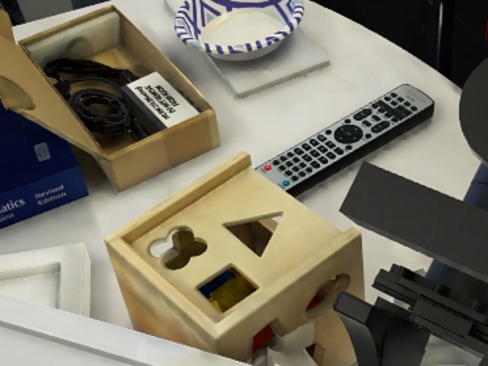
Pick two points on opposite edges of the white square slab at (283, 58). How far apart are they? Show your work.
Actual size ≈ 11.9 cm
Edge pixels: (220, 75), (319, 49)
Size in pixels = √((319 − 220)² + (75 − 49)²) = 102 px
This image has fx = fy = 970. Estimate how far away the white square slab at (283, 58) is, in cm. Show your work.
Depth = focal length × actual size ÷ size in pixels = 970 × 11.9 ÷ 102 = 113.2 cm
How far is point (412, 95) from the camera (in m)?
1.007
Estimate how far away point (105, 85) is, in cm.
110.3
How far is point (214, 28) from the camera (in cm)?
114.8
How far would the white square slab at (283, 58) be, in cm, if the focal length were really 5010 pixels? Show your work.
Depth = focal length × actual size ÷ size in pixels = 5010 × 11.9 ÷ 102 = 584.5 cm
